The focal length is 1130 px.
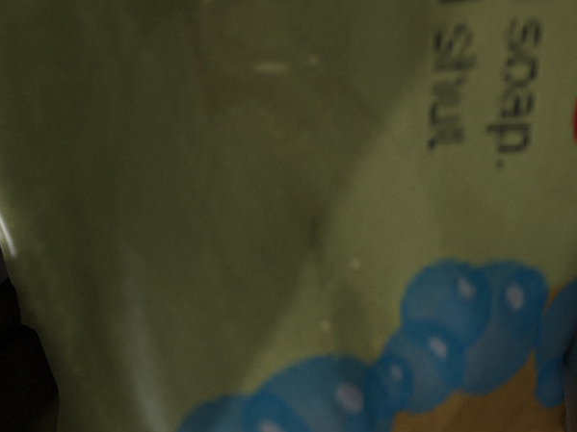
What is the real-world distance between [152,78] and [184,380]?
0.058 ft

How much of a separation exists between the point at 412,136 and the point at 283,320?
0.040 feet

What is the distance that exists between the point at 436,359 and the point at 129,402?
0.058 feet

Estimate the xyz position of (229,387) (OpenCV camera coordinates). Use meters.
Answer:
(-0.003, 0.009, 0.063)

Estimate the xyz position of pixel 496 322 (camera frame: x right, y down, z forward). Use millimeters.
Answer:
(12, 6, 67)

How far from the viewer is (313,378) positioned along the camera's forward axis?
0.064 m

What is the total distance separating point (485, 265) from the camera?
6.5 cm

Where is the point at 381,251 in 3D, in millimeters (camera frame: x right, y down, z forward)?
(5, 2, 63)

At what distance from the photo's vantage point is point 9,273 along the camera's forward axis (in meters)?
0.063

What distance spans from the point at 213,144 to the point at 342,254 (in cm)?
1.0

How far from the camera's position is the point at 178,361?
0.204 feet

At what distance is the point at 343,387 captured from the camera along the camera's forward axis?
0.213 feet

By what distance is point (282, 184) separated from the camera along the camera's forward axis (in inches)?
2.32

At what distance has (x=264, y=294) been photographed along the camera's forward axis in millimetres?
61

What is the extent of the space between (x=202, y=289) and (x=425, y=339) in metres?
0.014

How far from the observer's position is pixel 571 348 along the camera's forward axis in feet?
0.227

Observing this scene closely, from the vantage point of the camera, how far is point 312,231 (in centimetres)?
6.1
